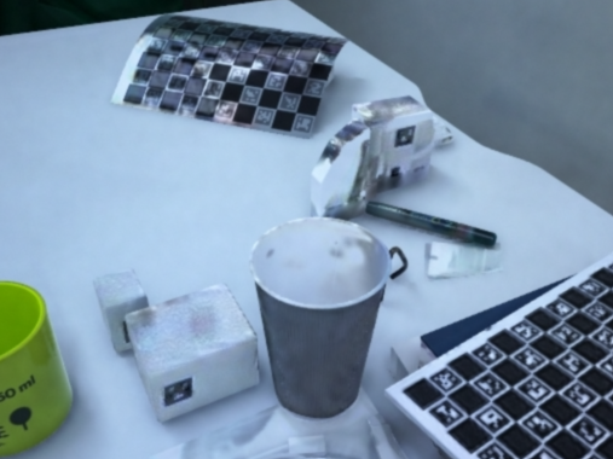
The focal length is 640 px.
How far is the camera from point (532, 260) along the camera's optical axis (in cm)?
65.3

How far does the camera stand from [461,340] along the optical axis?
1.529ft

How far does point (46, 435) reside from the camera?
48.0 centimetres

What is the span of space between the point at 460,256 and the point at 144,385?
1.091ft

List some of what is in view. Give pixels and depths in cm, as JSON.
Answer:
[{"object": "calibration sheet", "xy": [163, 57], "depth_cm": 93.5}, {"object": "small white box", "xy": [207, 324], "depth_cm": 49.9}, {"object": "grey paper cup", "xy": [330, 295], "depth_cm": 51.2}]

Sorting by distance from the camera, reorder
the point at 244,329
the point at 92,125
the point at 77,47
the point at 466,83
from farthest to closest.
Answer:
1. the point at 466,83
2. the point at 77,47
3. the point at 92,125
4. the point at 244,329

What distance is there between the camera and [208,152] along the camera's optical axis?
32.23 inches

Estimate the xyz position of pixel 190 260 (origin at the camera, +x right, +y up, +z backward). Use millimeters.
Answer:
(-116, -31, -649)

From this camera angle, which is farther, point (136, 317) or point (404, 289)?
point (404, 289)

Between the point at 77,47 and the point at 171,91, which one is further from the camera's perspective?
the point at 77,47

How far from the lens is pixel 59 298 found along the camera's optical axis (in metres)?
0.603

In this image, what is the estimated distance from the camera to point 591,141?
1.181 metres

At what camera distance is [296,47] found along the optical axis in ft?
3.005

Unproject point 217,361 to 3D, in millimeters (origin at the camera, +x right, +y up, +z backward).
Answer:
(-67, -99, -484)

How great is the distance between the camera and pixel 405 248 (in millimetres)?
667

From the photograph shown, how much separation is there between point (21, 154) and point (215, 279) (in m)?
0.352

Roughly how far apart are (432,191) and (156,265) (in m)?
0.326

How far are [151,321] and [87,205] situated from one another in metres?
0.271
